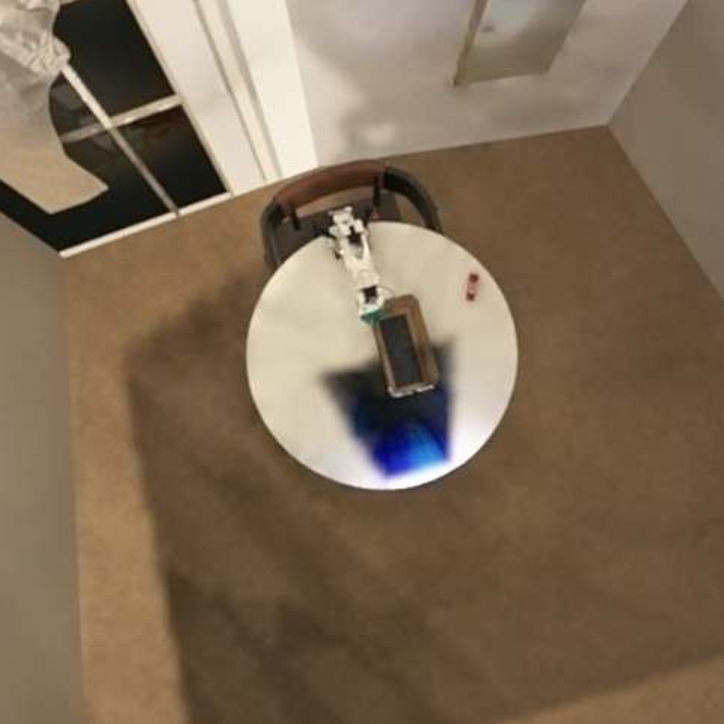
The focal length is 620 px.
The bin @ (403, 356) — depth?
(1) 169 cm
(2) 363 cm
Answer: (1) 169 cm
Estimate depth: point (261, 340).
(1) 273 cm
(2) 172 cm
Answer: (2) 172 cm
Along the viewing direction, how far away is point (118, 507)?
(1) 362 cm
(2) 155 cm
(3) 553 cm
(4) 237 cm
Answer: (4) 237 cm
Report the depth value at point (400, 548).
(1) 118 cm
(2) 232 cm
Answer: (2) 232 cm
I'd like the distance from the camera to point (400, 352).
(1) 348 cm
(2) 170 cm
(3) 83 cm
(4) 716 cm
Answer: (2) 170 cm
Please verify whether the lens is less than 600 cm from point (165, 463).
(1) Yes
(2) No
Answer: (1) Yes
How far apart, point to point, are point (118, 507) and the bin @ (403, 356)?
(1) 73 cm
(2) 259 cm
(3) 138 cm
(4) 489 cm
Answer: (3) 138 cm
